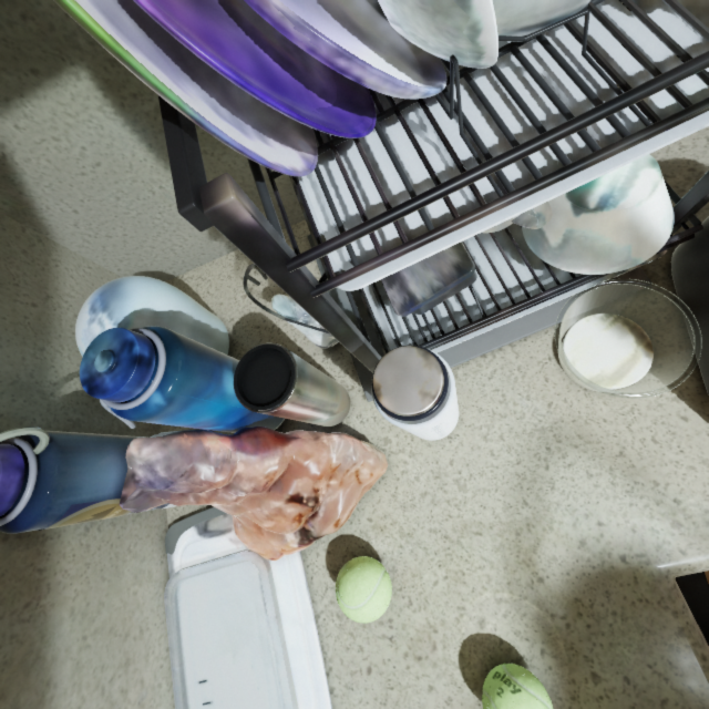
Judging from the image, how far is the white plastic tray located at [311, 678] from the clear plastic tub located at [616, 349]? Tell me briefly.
Best guess: 54 centimeters.

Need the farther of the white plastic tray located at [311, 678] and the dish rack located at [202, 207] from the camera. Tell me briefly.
The farther one is the white plastic tray.

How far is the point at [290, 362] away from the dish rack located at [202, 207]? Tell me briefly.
About 21 centimeters.

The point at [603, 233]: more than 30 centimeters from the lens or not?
Yes

